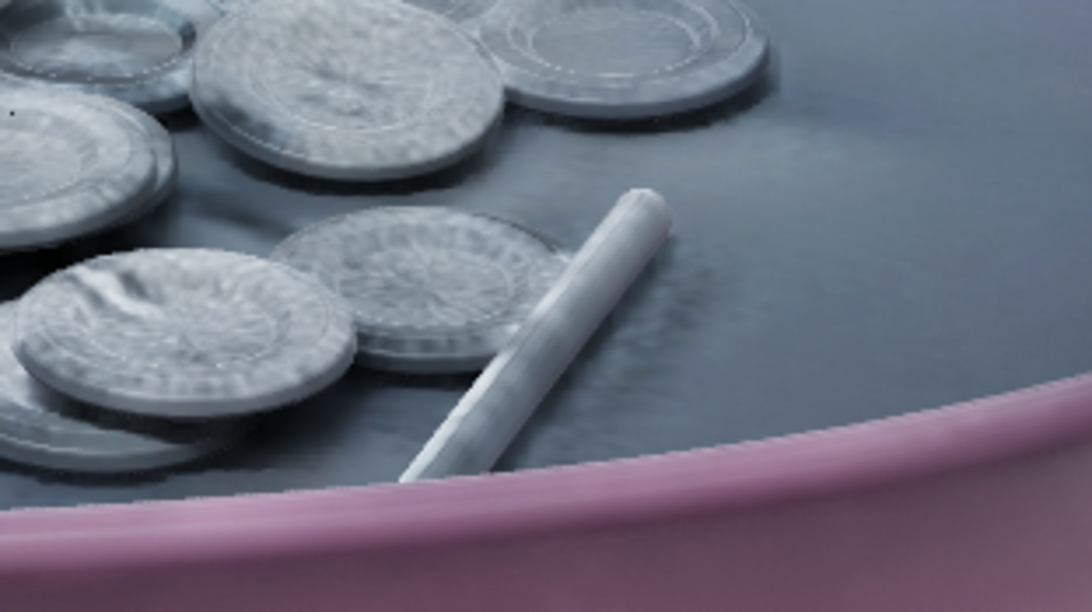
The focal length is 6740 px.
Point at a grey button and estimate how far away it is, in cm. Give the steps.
Location: (400, 75)
Edges: (189, 85), (503, 85)
Size in pixels = 503 - 189 = 314 px
Actual size ≈ 2.5 cm
Depth = focal length * actual size / size in pixels = 6740 * 2.5 / 314 = 53.7 cm
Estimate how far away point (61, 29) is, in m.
0.541
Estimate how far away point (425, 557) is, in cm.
41.5
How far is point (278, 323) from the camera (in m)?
0.485
